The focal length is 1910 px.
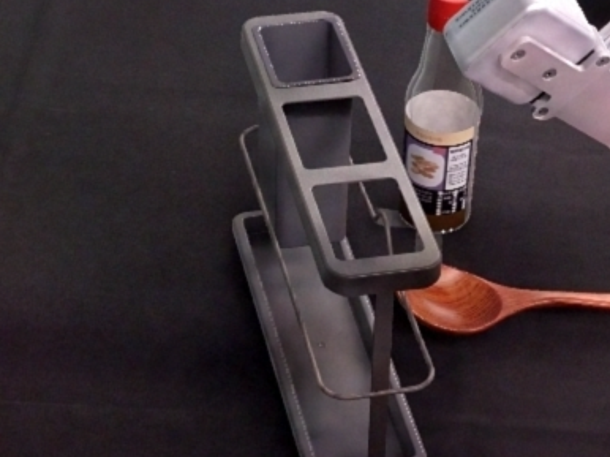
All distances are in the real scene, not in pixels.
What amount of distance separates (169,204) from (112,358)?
147mm

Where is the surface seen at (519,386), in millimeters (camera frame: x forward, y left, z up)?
(1108, -124, -91)

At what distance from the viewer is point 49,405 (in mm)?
1083

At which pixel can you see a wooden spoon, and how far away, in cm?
(454, 291), 116.2 cm

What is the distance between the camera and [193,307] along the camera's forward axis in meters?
1.153

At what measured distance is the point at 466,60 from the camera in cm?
70.4

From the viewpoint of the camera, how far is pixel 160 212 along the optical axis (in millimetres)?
1222

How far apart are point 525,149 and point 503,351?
20.2cm

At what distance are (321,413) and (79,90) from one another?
356 mm

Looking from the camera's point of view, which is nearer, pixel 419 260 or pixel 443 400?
pixel 419 260

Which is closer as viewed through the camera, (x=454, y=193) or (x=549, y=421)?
(x=549, y=421)

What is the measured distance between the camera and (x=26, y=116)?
4.260ft

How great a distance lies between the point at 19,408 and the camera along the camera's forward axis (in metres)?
1.081

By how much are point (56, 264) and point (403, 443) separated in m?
0.259

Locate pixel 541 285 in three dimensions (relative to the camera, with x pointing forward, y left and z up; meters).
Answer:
(1.178, -0.145, -0.035)

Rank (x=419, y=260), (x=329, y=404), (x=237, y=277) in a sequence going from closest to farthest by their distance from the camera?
(x=419, y=260)
(x=329, y=404)
(x=237, y=277)

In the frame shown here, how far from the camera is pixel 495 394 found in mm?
1102

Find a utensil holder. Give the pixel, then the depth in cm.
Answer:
(376,282), 93.7 cm

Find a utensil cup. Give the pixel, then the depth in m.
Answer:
[305,64], 1.123 m

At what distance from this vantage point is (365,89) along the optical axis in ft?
3.468
